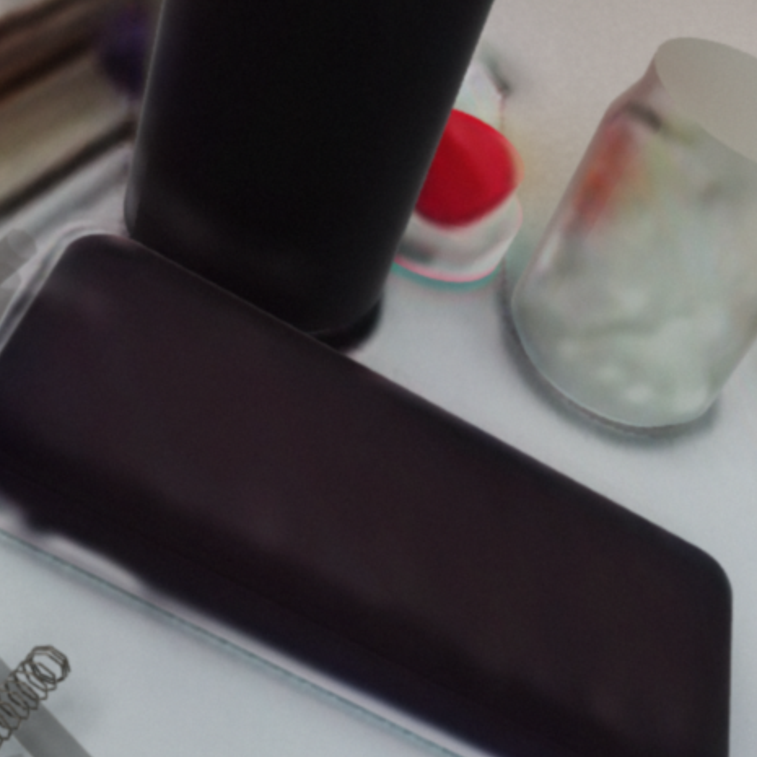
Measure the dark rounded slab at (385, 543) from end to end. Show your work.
Physical size: about 15.8 cm
Opposite edges: (1, 351), (730, 716)
Size in pixels = sqrt((730 - 1)^2 + (716 - 351)^2) = 815 px
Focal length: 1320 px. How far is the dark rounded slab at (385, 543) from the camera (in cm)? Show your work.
Depth = focal length * physical size / size in pixels = 1320 * 15.8 / 815 = 25.6 cm
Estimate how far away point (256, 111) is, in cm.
26.8
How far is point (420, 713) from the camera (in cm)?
24.9
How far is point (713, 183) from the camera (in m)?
0.29
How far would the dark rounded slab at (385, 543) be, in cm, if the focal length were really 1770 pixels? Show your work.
Depth = focal length * physical size / size in pixels = 1770 * 15.8 / 815 = 34.3 cm
